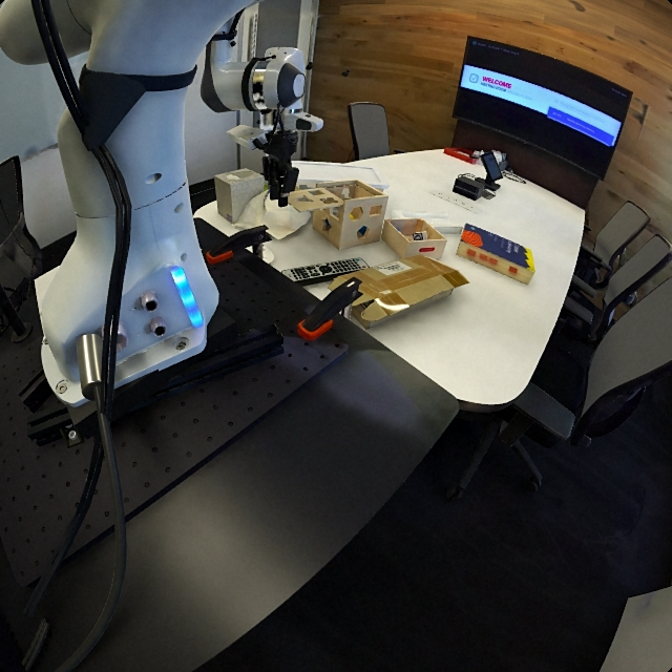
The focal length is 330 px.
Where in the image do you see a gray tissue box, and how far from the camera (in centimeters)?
(227, 193), 82.4 centimeters

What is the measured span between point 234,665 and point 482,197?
2.12 meters

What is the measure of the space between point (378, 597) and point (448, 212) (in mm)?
1407

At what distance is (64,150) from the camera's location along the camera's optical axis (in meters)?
0.15

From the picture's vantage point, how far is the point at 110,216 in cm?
19.6

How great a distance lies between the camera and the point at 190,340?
29.0 cm

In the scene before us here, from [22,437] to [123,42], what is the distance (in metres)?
0.39

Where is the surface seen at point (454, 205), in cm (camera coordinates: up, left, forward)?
(53.9, -48.7, 120.7)

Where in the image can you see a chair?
[530,415]

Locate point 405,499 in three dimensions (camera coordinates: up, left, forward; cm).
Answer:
(-61.4, -26.3, 110.0)

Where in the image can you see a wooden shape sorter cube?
(363, 194)

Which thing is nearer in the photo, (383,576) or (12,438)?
(12,438)

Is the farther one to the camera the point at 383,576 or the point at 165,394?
the point at 383,576

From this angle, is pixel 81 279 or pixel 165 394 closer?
pixel 81 279

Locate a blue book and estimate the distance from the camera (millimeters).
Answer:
[473, 250], 860 millimeters

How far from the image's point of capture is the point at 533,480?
3.622 ft

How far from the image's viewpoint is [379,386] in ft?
1.18

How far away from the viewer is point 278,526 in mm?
244

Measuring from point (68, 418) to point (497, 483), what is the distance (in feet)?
4.66

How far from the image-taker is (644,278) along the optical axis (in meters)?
0.85

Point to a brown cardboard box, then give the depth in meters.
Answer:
(401, 277), 0.658 meters

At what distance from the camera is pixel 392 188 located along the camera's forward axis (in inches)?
48.92
